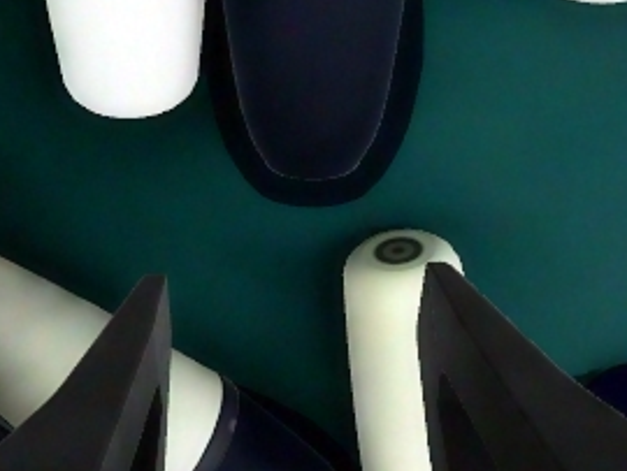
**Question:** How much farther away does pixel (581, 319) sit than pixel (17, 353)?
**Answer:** 1.9 in

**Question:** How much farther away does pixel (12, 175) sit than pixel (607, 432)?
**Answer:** 4.5 in

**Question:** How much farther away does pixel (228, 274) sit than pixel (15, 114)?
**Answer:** 1.2 in

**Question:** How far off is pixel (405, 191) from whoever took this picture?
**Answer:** 8.3 in

